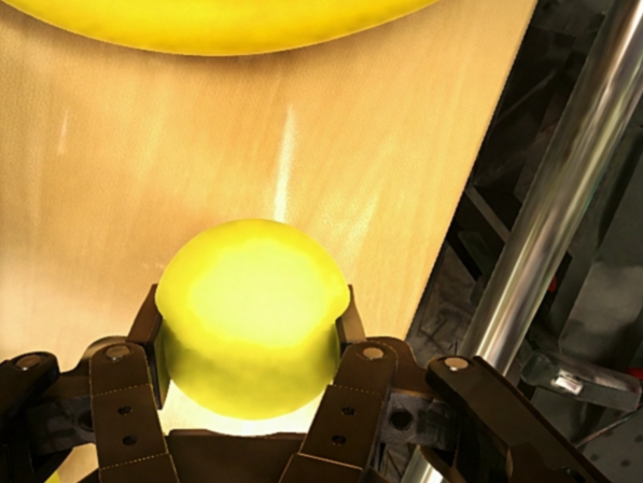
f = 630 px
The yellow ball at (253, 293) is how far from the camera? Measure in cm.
approximately 15.9 cm
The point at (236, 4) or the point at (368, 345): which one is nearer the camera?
the point at (368, 345)
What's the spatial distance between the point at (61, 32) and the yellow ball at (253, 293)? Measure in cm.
approximately 12.5 cm
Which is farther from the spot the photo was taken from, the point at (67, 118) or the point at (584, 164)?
the point at (584, 164)
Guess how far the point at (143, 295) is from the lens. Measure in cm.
approximately 25.8 cm
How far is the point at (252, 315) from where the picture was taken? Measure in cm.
approximately 15.8 cm
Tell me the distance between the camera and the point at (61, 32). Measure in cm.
approximately 21.6 cm
